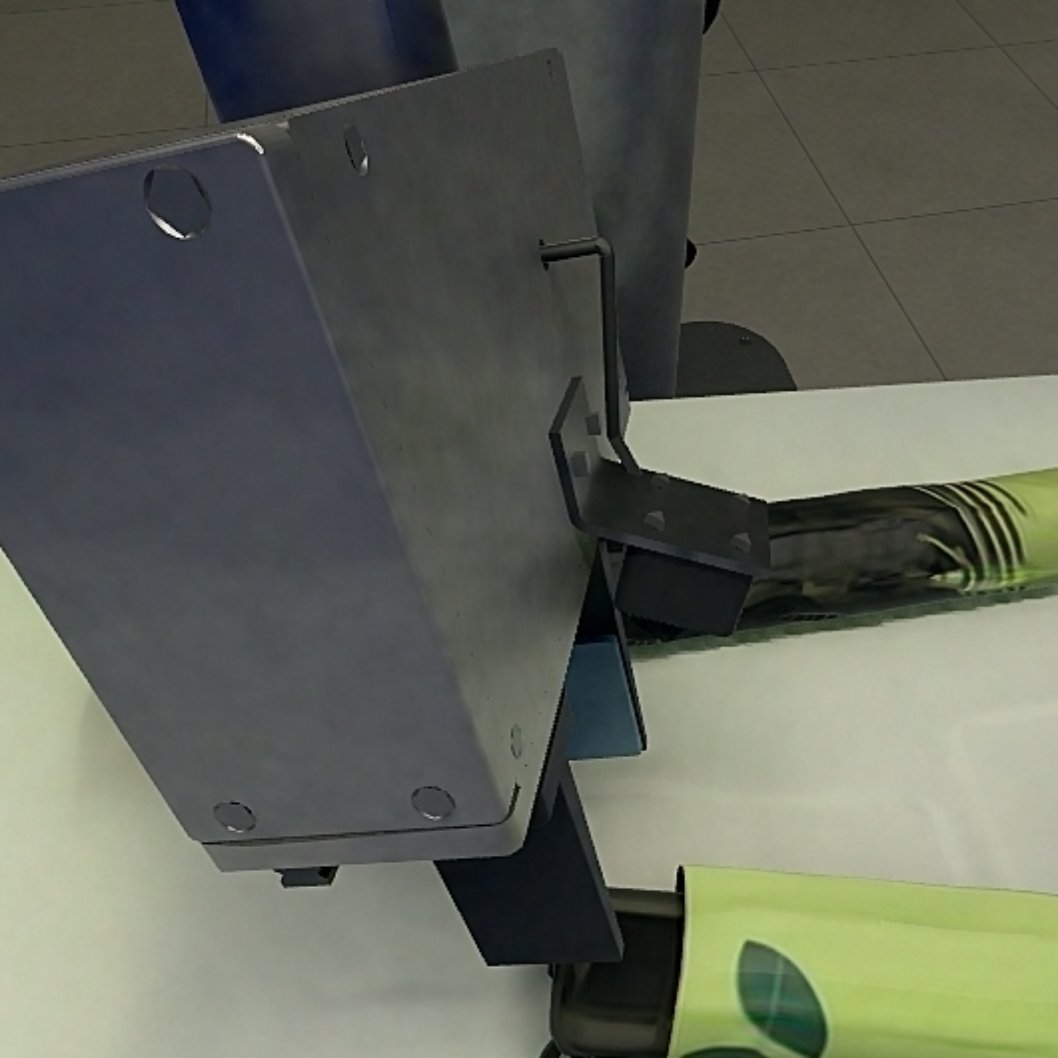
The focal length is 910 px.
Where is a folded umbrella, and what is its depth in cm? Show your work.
Position in the image: (867, 567)
Endpoints: (912, 485), (929, 602)
Span in the image = √((929 − 912)² + (602 − 485)²) = 118 px
Real span ≈ 4.3 cm
Depth = focal length × real span / span in the image = 910 × 4.3 / 118 = 33.2 cm
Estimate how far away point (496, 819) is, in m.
0.110
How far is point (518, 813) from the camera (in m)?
0.114
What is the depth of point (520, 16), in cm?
31.3
